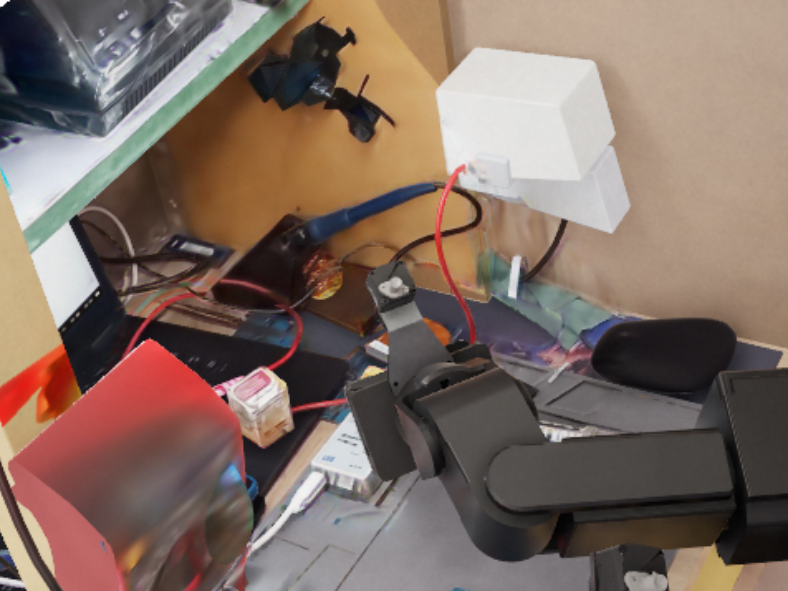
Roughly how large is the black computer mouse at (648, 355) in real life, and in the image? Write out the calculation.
Actual span ≈ 11.4 cm
Endpoints: (591, 355), (733, 355)
Apparent span = 733 - 591 = 142 px
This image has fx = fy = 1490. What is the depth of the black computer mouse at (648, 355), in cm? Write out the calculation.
Depth = focal length × actual span / apparent span = 1490 × 11.4 / 142 = 119.6 cm
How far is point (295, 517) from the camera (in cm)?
112.4
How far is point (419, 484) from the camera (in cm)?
114.0
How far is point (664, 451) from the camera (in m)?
0.902
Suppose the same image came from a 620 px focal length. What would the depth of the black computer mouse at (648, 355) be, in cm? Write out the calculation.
Depth = focal length × actual span / apparent span = 620 × 11.4 / 142 = 49.8 cm
